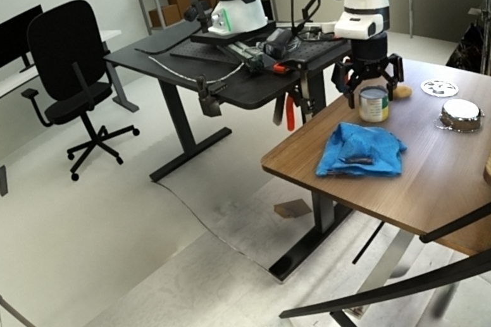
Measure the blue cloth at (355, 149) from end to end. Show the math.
True size ≈ 14.1 cm
Endpoints: (325, 148), (399, 152)
Size in the image = sqrt((399 - 325)^2 + (152 - 148)^2) = 74 px
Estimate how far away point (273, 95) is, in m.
0.732
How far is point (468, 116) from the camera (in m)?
0.587
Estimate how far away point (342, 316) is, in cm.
73.5
